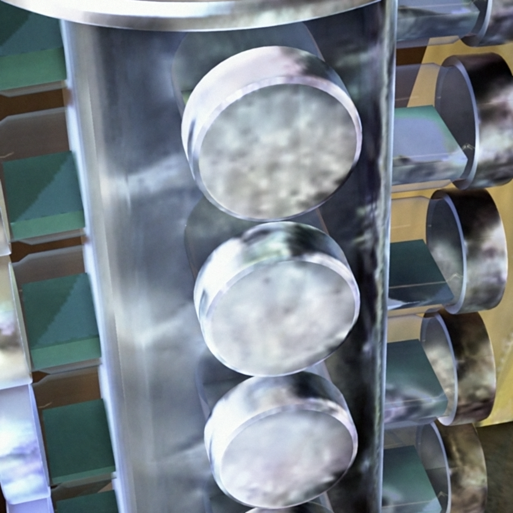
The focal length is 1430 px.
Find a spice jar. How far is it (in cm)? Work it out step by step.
Location: (253, 273)
Endpoints: (194, 294), (349, 267)
Apparent size = √((349 - 194)² + (294 - 267)²) = 157 px
Actual size ≈ 4.5 cm
Distance = focal length × actual size / apparent size = 1430 × 4.5 / 157 = 41.0 cm
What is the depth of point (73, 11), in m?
0.365
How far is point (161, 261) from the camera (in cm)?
44.1
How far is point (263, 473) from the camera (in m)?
0.444
